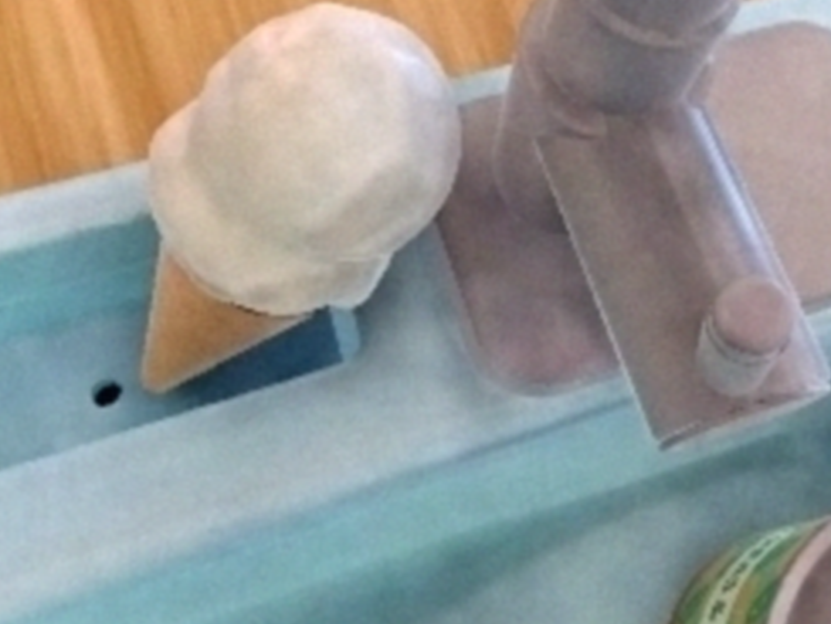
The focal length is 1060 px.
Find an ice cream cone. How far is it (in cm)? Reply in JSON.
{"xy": [286, 133], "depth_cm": 13.7}
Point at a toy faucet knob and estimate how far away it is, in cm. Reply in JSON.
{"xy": [724, 354], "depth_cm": 10.5}
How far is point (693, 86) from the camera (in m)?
0.145
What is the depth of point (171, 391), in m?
0.208
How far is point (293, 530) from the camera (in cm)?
16.9
